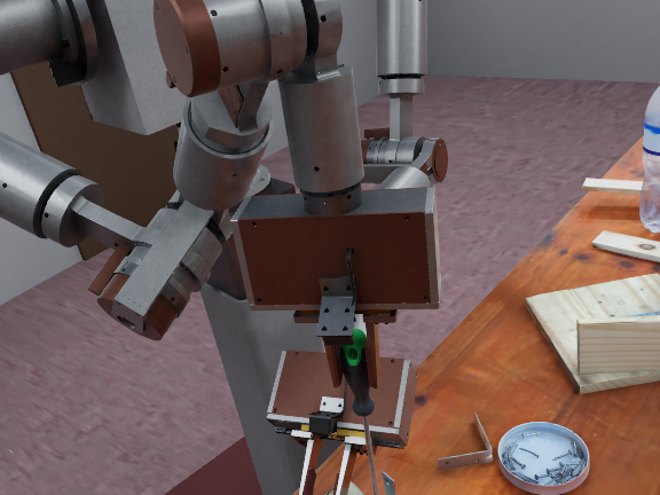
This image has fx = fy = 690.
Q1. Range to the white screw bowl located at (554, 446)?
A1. 788 mm

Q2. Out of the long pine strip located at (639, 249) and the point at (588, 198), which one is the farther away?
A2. The point at (588, 198)

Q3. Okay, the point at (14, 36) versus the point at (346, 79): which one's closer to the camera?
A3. The point at (346, 79)

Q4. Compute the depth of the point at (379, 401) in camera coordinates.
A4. 729 mm

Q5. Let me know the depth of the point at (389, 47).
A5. 1086 mm

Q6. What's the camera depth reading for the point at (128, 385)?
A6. 2421 mm

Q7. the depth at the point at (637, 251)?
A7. 1095 mm

